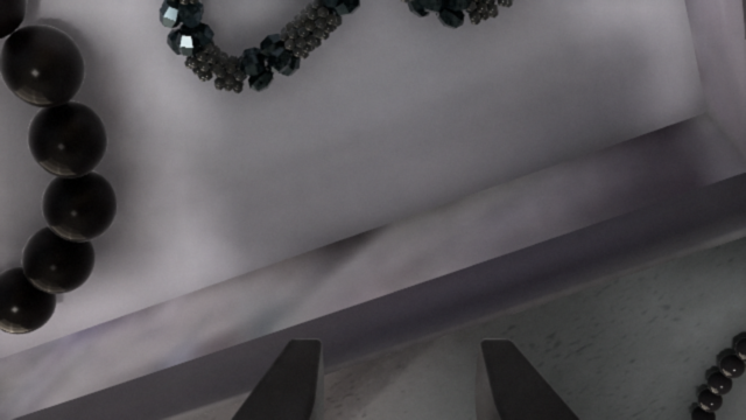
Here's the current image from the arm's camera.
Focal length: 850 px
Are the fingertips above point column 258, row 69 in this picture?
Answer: no
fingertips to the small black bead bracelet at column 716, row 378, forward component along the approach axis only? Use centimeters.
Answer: 7.9
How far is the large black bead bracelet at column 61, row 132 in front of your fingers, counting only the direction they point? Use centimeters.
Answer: 6.1
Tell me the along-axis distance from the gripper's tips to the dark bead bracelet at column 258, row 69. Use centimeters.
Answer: 6.7
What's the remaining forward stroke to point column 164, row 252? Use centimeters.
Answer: 7.6
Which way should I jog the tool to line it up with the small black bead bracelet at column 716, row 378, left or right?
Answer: right
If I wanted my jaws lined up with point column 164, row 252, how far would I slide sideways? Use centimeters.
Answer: 5.2 left
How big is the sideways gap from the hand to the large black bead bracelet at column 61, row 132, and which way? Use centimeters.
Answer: 6.4 left
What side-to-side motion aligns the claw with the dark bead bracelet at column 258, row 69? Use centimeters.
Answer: 2.6 left
